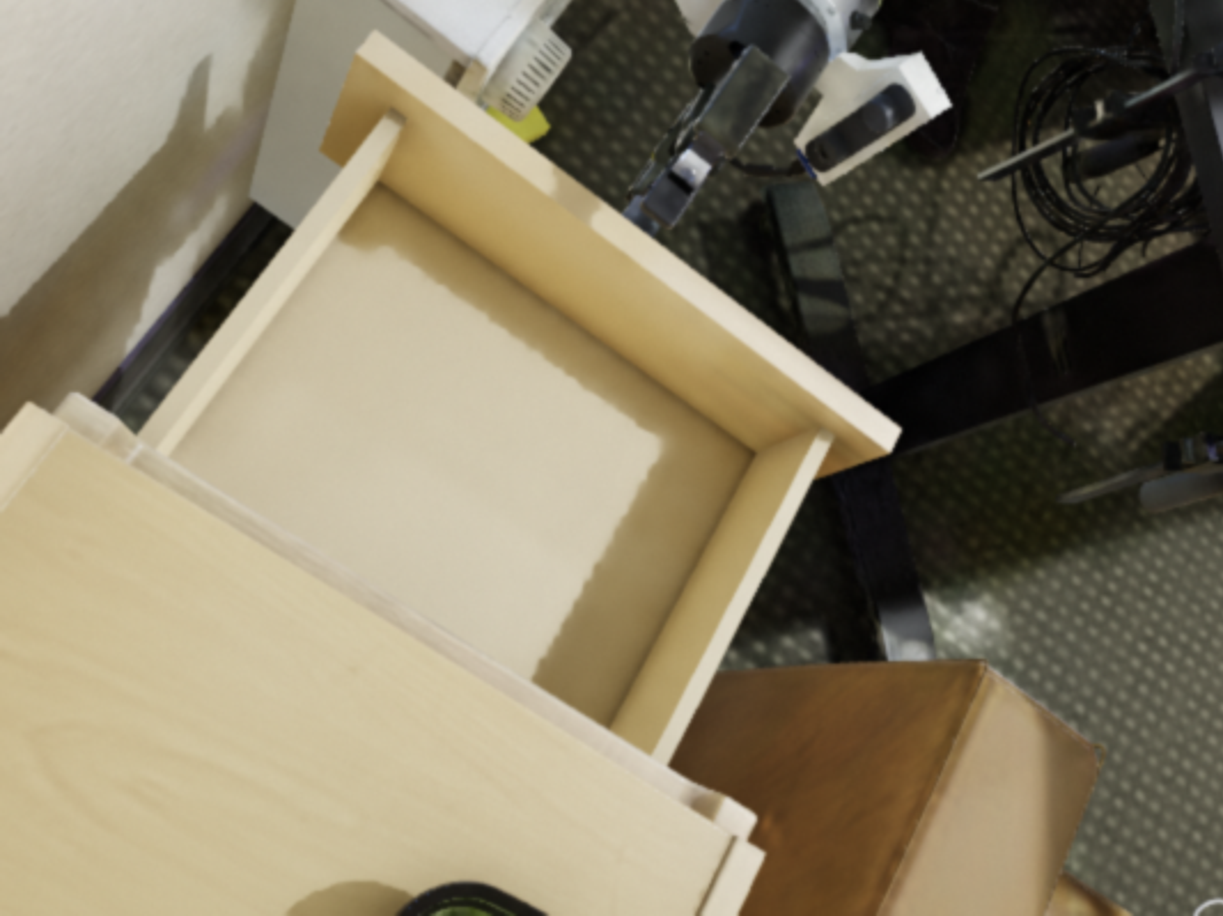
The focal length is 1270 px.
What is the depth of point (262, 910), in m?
0.53
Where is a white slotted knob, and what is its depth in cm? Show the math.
Pixel: (505, 95)
Opposite edges: (499, 110), (554, 32)
Span in the image = √((554 − 499)² + (110 − 32)²) = 95 px
Actual span ≈ 6.1 cm
Distance = focal length × actual span / span in the image = 1270 × 6.1 / 95 = 81.5 cm
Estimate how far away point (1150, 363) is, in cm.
104.3
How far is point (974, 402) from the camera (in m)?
1.25
